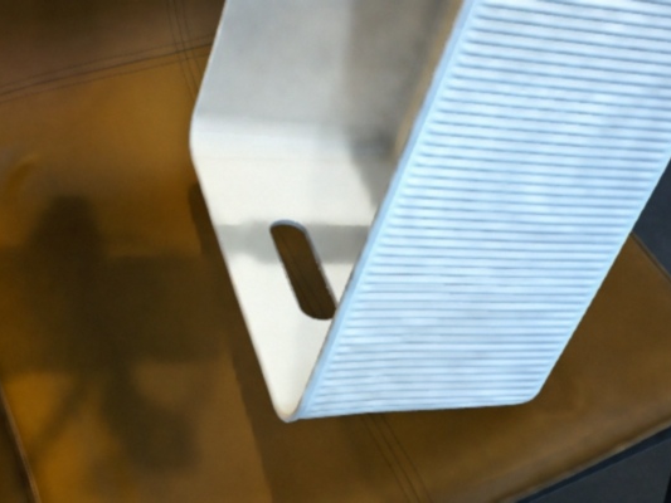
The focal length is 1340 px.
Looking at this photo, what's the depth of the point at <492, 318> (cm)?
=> 73.5
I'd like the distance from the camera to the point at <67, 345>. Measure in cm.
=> 85.7
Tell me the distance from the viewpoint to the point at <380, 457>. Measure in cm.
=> 83.8
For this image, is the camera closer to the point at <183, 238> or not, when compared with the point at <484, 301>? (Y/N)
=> N.
